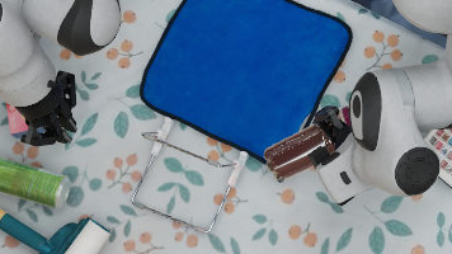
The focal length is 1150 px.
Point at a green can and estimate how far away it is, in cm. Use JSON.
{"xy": [1, 170], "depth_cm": 192.9}
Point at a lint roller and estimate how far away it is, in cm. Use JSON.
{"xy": [59, 253], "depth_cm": 191.7}
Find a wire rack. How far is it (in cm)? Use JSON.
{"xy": [164, 132], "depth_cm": 197.5}
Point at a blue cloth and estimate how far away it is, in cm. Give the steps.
Pixel: (262, 76)
Edge pixels: (166, 26), (320, 100)
Apparent size = sqrt((320 - 166)**2 + (100 - 26)**2) = 171 px
Physical size ~ 30.5 cm
Depth = focal length * physical size / apparent size = 1150 * 30.5 / 171 = 205.1 cm
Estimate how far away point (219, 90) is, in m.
2.019
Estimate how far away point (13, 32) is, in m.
1.543
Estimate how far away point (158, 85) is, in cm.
201.7
